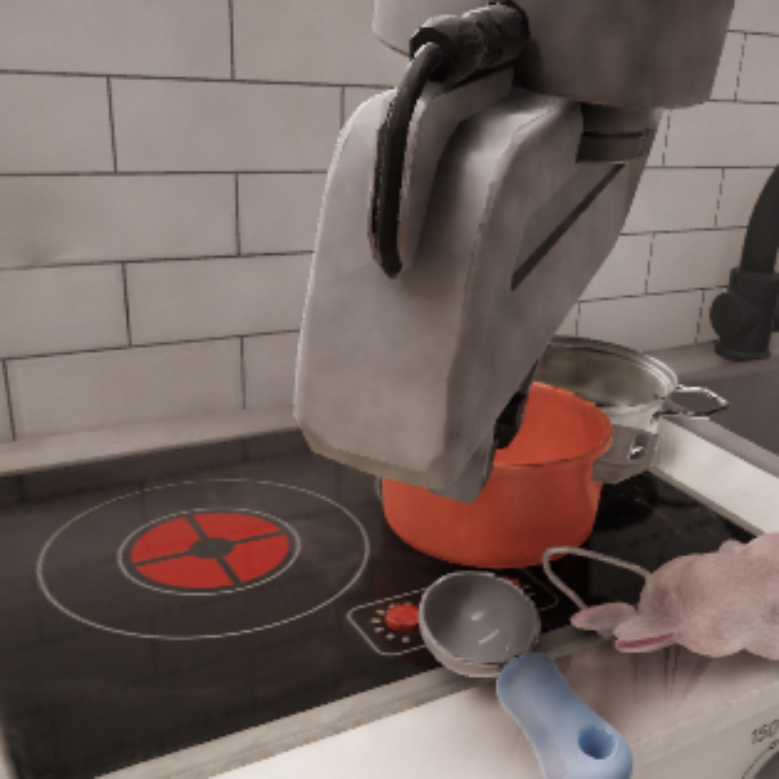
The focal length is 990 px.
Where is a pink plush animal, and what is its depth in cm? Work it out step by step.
Pixel: (772, 616)
Edge pixels: (703, 553), (710, 657)
Apparent span = √((710 − 703)² + (657 − 553)²) = 104 px
Real span ≈ 3.2 cm
Distance from the camera = focal length × real span / apparent span = 990 × 3.2 / 104 = 30.5 cm
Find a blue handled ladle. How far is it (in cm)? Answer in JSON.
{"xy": [460, 631], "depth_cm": 30.0}
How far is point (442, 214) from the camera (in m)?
0.183
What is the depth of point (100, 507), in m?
0.360
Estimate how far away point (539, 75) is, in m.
0.217
